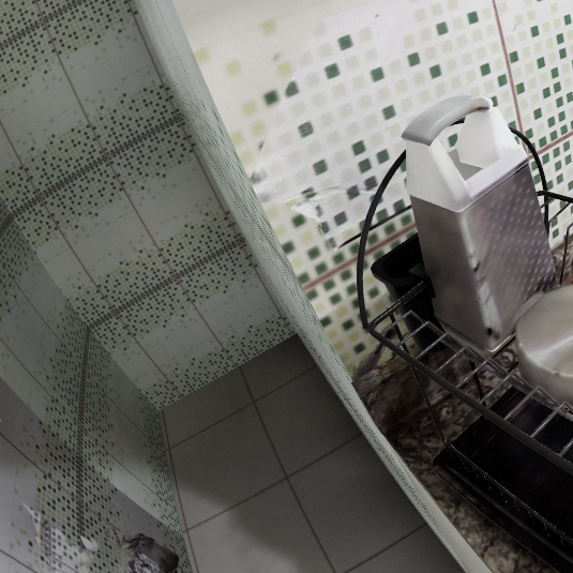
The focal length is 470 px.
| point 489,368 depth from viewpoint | 33cm |
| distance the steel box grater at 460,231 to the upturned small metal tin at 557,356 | 11cm |
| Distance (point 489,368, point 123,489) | 145cm |
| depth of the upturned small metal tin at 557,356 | 27cm |
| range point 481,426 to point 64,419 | 129cm |
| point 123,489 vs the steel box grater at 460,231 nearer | the steel box grater at 460,231 |
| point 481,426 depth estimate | 47cm |
